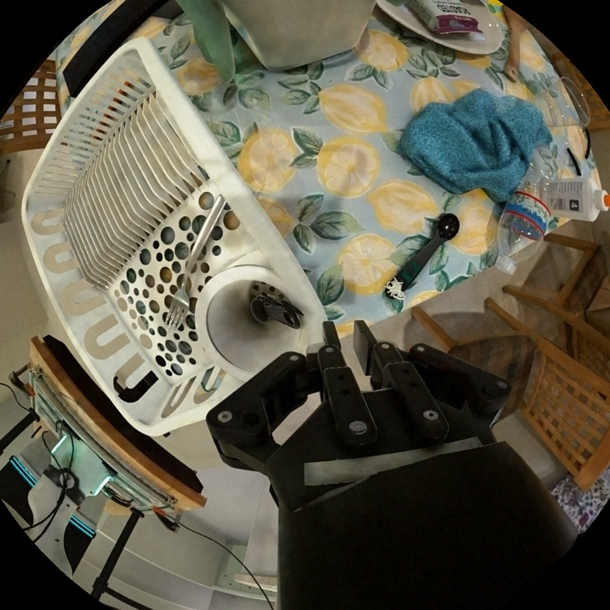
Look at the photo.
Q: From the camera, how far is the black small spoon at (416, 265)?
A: 0.283m
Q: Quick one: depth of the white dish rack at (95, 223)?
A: 0.273m
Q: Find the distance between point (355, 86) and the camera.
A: 0.221m
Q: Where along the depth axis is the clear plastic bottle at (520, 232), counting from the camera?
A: 0.208m
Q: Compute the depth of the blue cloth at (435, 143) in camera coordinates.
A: 0.206m
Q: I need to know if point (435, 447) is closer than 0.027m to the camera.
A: no
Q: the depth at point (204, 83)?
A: 0.227m
